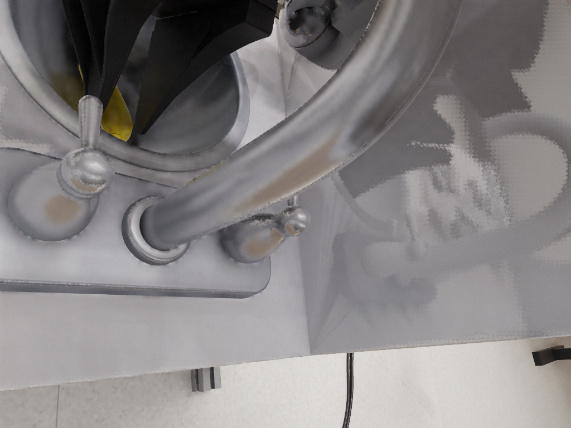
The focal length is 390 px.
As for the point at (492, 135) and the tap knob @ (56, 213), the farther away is the point at (492, 135).
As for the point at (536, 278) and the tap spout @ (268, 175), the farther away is the point at (536, 278).
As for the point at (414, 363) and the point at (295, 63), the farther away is the point at (414, 363).
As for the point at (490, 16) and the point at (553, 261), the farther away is the point at (490, 16).
